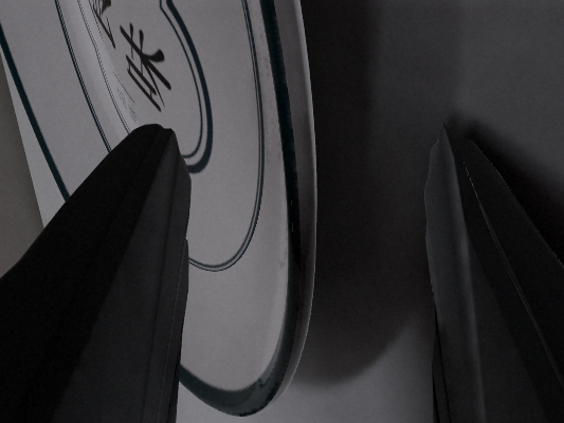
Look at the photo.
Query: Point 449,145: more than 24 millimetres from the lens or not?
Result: Yep.
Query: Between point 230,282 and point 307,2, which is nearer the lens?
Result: Point 307,2.
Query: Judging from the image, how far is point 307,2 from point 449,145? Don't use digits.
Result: Thirty-six millimetres.
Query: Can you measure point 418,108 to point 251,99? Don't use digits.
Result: Thirty-one millimetres.
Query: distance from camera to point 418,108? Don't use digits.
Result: Seventy-two millimetres.
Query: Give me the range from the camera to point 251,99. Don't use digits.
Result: Ninety-three millimetres.
